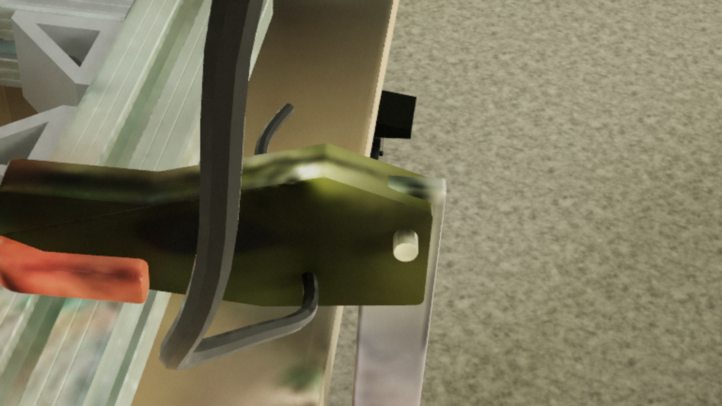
**I need the depth offset of pixel (525,308) relative to pixel (222,98), please. Tell me briefly.**
Roughly 1.279 m farther from the camera.

**Can you tell how far pixel (271,350) is from the camera? Tell me briefly.**
Close to 0.326 m.

**From the camera's point of view, how much farther is pixel (351,89) than pixel (126,309)? Tell me briefly.**
0.136 m, approximately.

**Please compare pixel (699,260) and pixel (50,374) and say which is nearer to the camera. Answer in a sentence.**
Pixel (50,374) is the nearer one.

**Not the pixel distance, the real one: how far is pixel (126,309) from pixel (351,89)? Answer in a sentence.**
I get 0.162 m.

